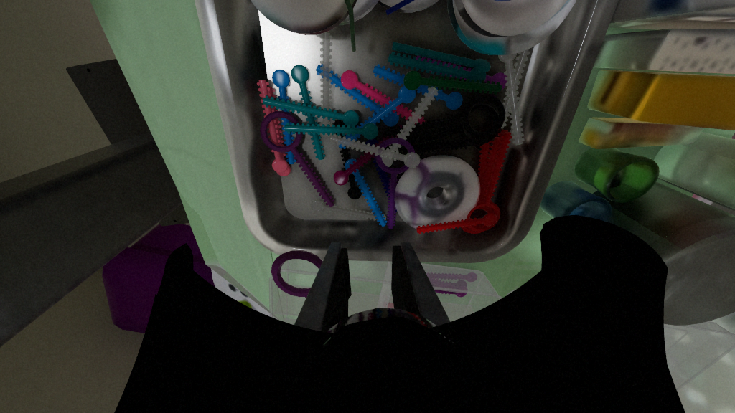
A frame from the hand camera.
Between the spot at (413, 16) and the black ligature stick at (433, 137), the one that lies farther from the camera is the black ligature stick at (433, 137).
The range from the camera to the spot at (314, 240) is 21.5 cm.
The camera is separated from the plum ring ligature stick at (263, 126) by 17.5 cm.
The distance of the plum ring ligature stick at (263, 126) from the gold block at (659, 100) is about 22.3 cm.
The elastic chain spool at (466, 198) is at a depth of 20.0 cm.
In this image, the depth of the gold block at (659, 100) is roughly 14.2 cm.
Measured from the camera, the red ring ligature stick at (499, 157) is 18.5 cm away.
